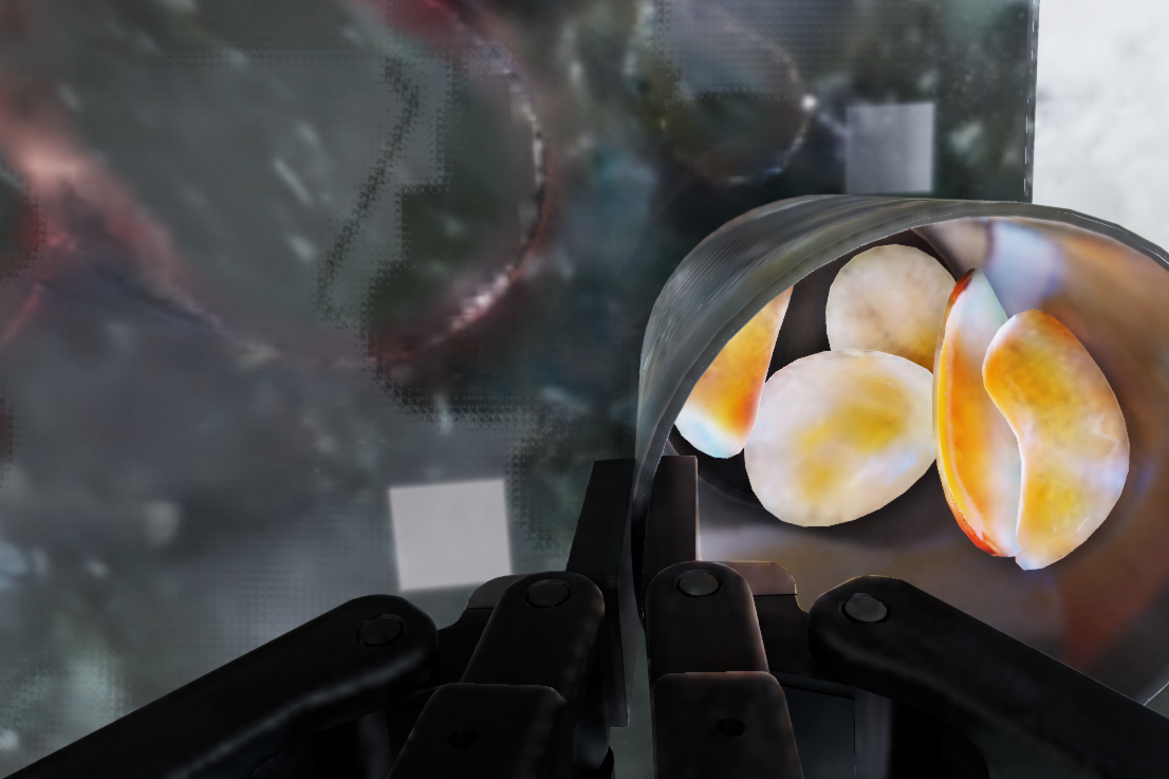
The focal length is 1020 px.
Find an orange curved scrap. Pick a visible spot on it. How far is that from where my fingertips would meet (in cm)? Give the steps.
Where the fingertips would meet: at (649, 516), depth ≈ 16.3 cm
Orange curved scrap: at (1027, 385), depth ≈ 18.9 cm
Ahead = object depth - fingertip depth = 18.9 - 16.3 = 2.6 cm
Right of the fingertips ≈ 6.9 cm
Down from the fingertips ≈ -1.8 cm
Straight-line distance = sqrt(ahead^2 + right^2 + down^2) = sqrt(2.6^2 + 6.9^2 + (-1.8)^2) = 7.6 cm
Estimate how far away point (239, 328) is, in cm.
23.6
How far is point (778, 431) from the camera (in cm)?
22.1
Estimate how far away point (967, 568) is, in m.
0.20
